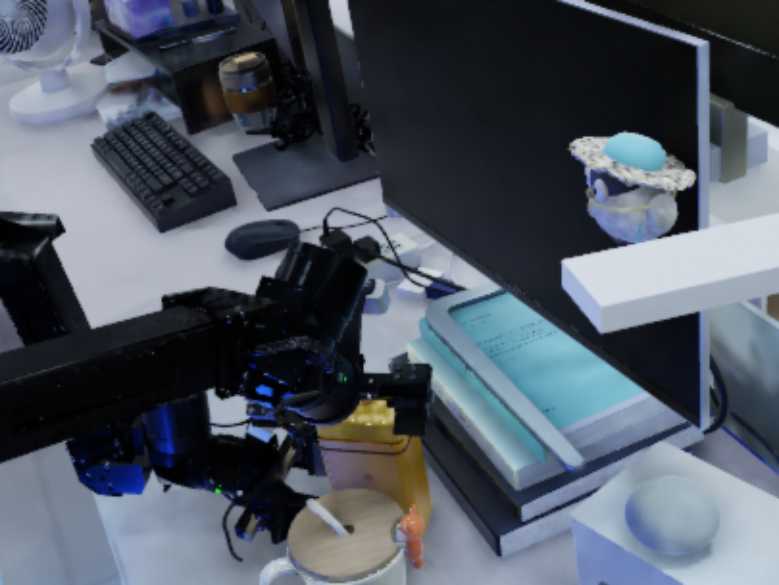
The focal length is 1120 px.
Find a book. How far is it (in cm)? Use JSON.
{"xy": [501, 453], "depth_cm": 101.6}
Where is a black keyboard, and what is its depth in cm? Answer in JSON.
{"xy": [174, 162], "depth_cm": 175.6}
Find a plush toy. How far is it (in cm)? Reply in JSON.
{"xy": [639, 176], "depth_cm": 68.6}
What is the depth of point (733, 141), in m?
1.21
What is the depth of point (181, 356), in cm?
70.0
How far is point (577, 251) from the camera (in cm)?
89.8
